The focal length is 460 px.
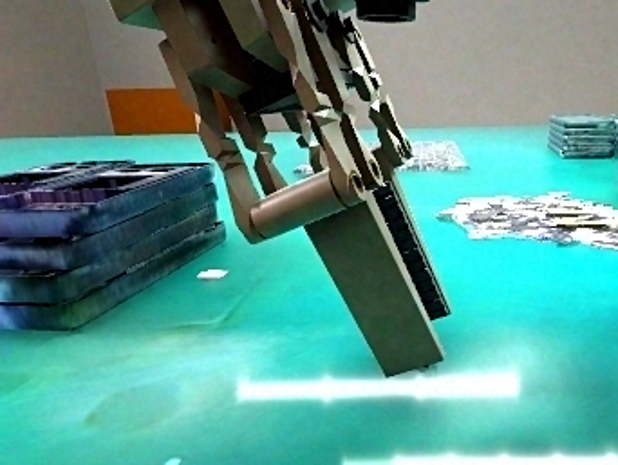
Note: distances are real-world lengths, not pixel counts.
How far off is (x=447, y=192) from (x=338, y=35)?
0.30 meters

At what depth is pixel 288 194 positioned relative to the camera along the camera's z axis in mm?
114

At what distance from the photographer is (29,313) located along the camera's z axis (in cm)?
22.4

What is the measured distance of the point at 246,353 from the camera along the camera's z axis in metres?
0.18

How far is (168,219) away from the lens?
0.28 m

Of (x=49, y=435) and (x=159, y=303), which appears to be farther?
(x=159, y=303)

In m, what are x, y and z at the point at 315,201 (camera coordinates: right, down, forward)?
(0.004, -0.007, 0.111)

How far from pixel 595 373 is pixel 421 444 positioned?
0.07 m

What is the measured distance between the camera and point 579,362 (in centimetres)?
14.1

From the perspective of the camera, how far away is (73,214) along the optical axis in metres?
0.22

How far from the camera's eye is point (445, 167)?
0.53 metres

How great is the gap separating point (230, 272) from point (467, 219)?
0.532 ft

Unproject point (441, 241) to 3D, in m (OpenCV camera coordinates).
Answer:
(0.088, 0.006, 0.282)

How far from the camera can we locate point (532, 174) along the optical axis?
0.47 meters

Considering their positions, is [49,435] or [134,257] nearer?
[49,435]

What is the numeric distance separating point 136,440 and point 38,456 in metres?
0.02
